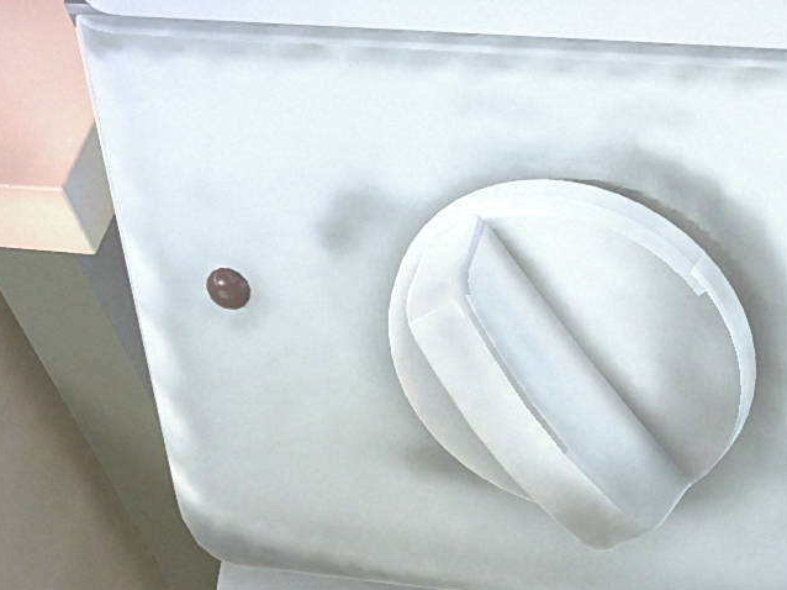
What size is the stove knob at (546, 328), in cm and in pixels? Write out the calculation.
Real size: about 5.4 cm
Opposite edges: (419, 232), (720, 458)
Size in the image = sqrt((720 - 419)^2 + (458 - 232)^2) = 376 px
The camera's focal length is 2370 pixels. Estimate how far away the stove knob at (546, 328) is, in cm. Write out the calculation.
Distance = focal length * real size / size in the image = 2370 * 5.4 / 376 = 34.0 cm
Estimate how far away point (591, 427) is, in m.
0.334
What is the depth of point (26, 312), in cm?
39.9
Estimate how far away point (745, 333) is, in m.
0.336
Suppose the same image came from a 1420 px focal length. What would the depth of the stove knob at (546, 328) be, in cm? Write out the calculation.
Distance = focal length * real size / size in the image = 1420 * 5.4 / 376 = 20.4 cm
